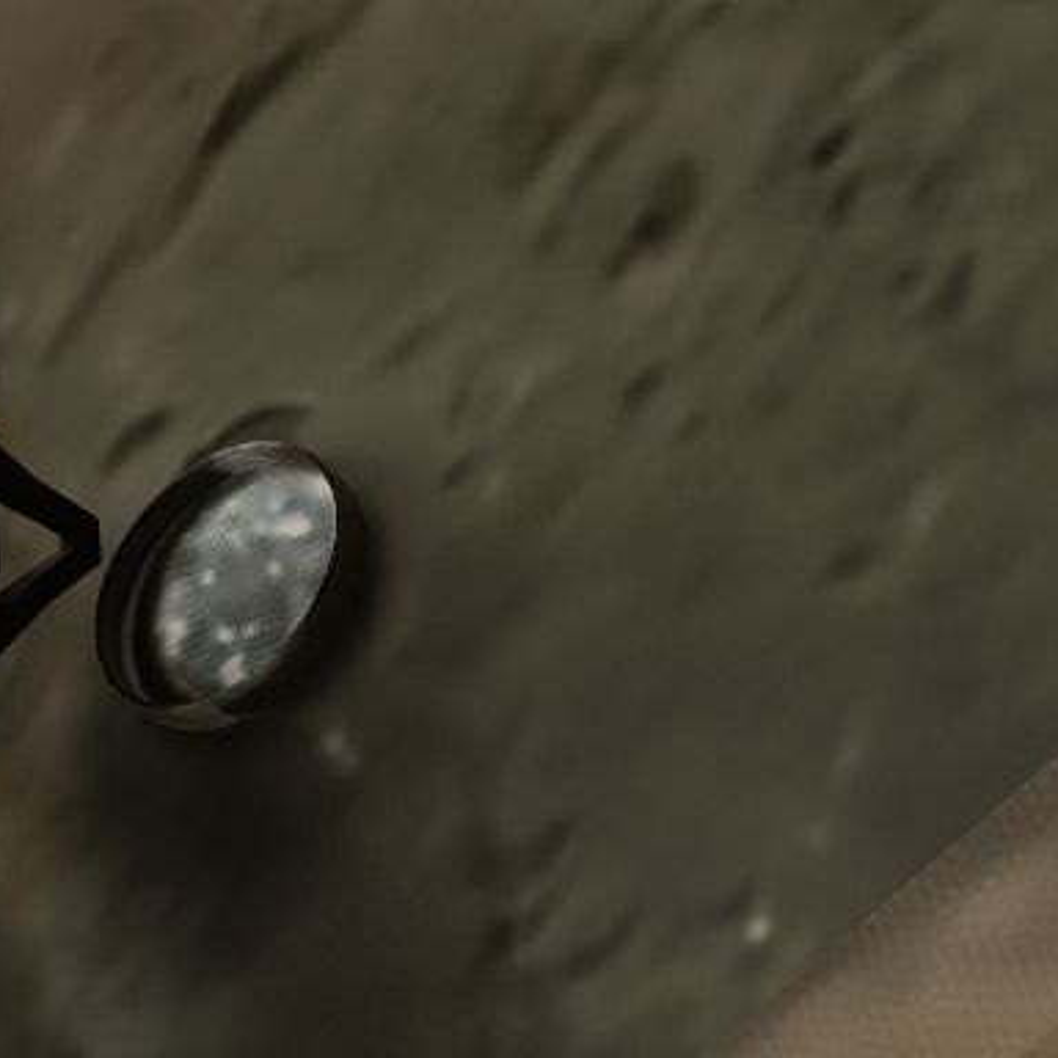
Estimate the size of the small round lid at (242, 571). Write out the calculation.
True span ≈ 9.3 cm
Edges: (131, 702), (330, 470)
Span in the image = √((330 - 131)² + (702 - 470)²) = 306 px
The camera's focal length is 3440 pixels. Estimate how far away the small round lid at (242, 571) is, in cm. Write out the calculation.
Distance from the camera = focal length × true span / span in the image = 3440 × 9.3 / 306 = 104.5 cm
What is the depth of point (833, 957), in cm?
67.5
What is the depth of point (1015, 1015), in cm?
64.5
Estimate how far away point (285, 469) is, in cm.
106.1
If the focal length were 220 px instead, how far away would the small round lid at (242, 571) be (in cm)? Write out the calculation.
Distance from the camera = focal length × true span / span in the image = 220 × 9.3 / 306 = 6.7 cm
